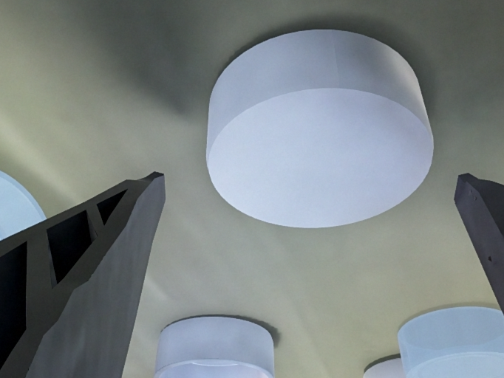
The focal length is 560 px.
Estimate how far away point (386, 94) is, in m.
0.07
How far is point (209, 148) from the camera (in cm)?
8.1
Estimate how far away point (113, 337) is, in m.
0.06
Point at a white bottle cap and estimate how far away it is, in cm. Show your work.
Position in the image: (295, 148)
Edges: (207, 128), (430, 128)
Apparent size = 430 - 207 = 223 px
Physical size: about 3.1 cm
Distance = focal length * physical size / apparent size = 560 * 3.1 / 223 = 7.8 cm
